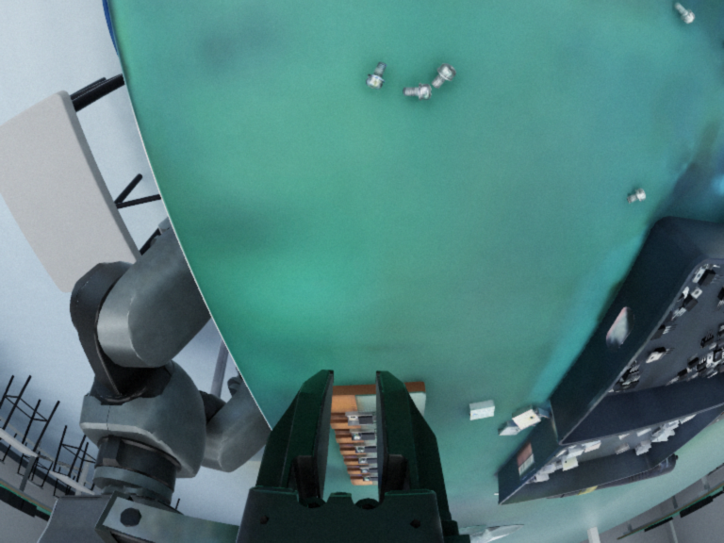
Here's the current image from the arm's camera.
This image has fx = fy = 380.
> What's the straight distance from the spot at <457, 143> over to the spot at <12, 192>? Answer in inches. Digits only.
27.3
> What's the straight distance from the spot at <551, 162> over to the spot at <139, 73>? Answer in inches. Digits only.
5.9
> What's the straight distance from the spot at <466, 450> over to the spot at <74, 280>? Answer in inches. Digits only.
27.1
